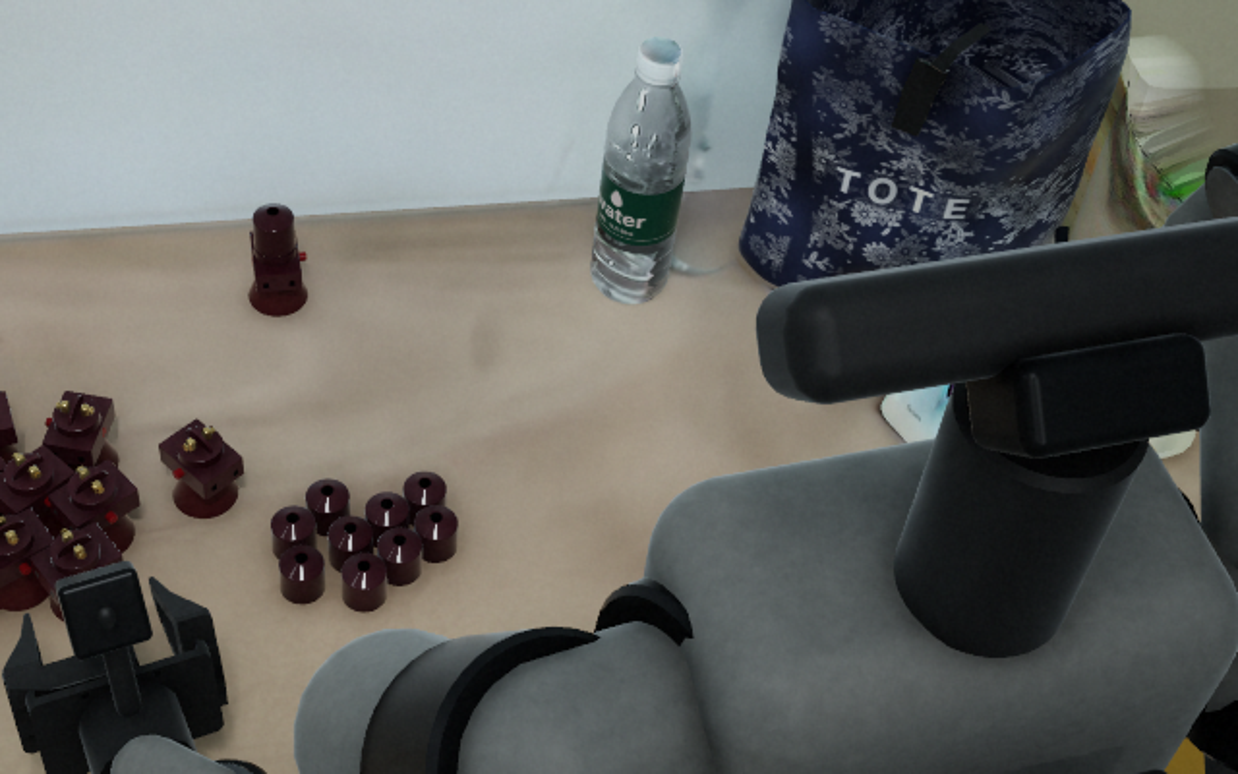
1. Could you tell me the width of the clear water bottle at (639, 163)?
~0.2 feet
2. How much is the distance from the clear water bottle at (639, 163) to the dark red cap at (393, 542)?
~1.0 feet
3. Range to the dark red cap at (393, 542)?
~4.0 feet
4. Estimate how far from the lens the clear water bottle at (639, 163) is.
~4.3 feet
